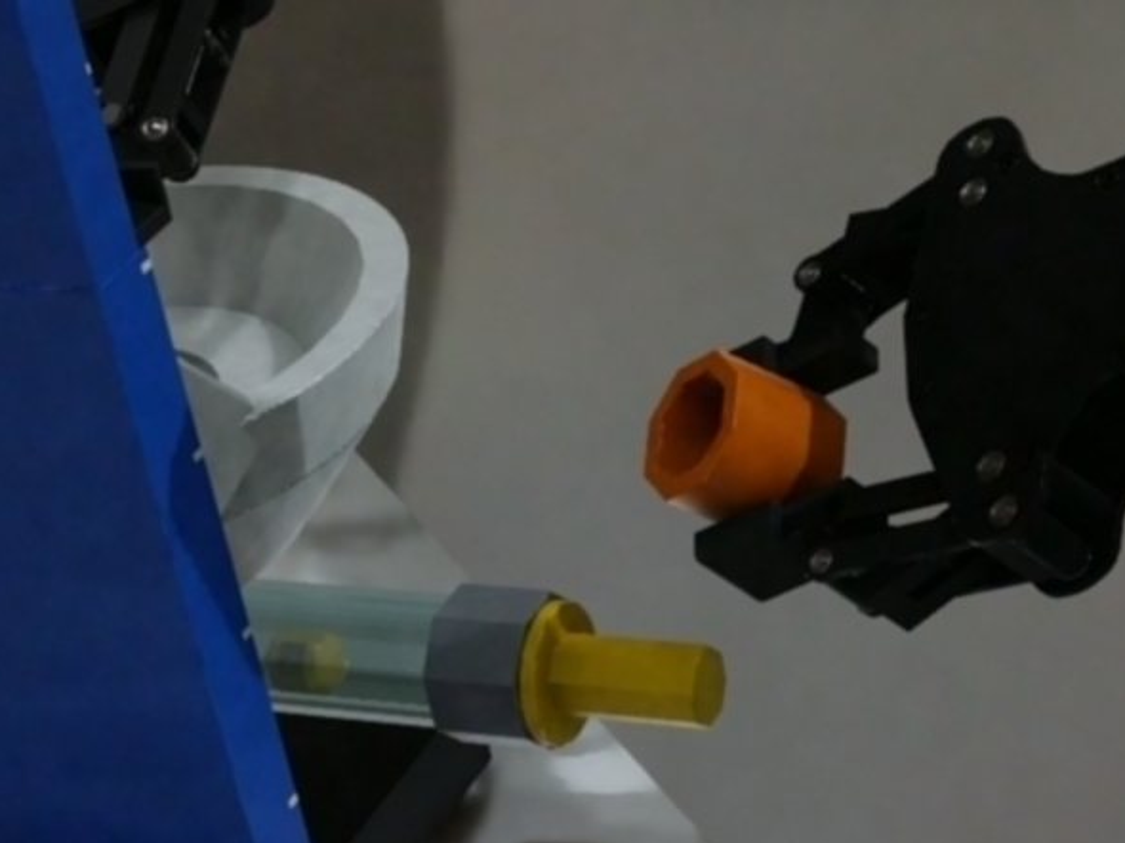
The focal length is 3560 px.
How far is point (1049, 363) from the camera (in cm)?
61.6
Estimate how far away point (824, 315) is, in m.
0.670
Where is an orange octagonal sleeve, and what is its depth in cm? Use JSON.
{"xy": [727, 468], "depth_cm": 65.1}
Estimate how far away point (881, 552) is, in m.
0.629
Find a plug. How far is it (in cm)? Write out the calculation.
Position in the image: (563, 687)
Endpoints: (520, 674), (726, 674)
Size in the image = 726 - 520 = 206 px
True size ≈ 3.9 cm
Distance = focal length * true size / size in the image = 3560 * 3.9 / 206 = 67.4 cm
